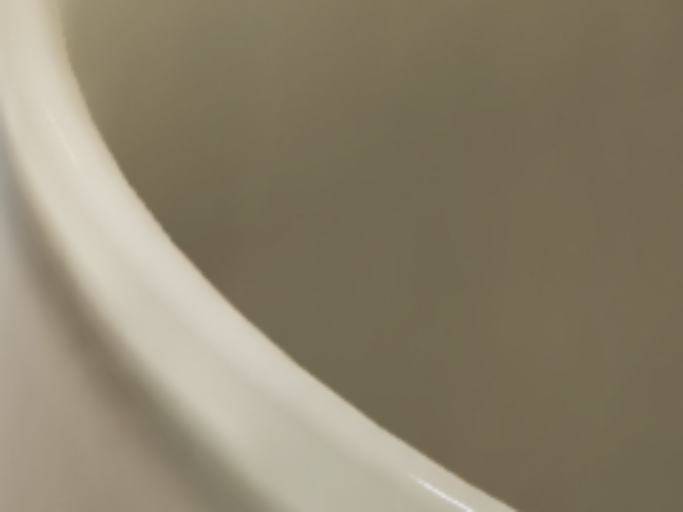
Prompt: Can you tell if the spot at pixel (596, 462) is more than 50 inches away from the camera? True or false?
Response: false

Prompt: Estimate the distance between the camera and the spot at pixel (584, 470). (in inches) No need to be exact. Digits only.
Response: 22

Prompt: Please tell me the depth of the spot at pixel (342, 322) as seen from the camera. (in inches) No need to be exact. Digits only.
Response: 22

Prompt: How long would a straight line from the spot at pixel (610, 248) to the spot at pixel (249, 81) be? (in inches) No need to be exact. Digits only.
Response: 2

Prompt: From where this photo was taken, how far away is the spot at pixel (618, 86)? (in inches) No need to be exact. Digits only.
Response: 22

Prompt: please estimate depth for the spot at pixel (610, 248)
(in inches) No need to be exact. Digits only.
Response: 22

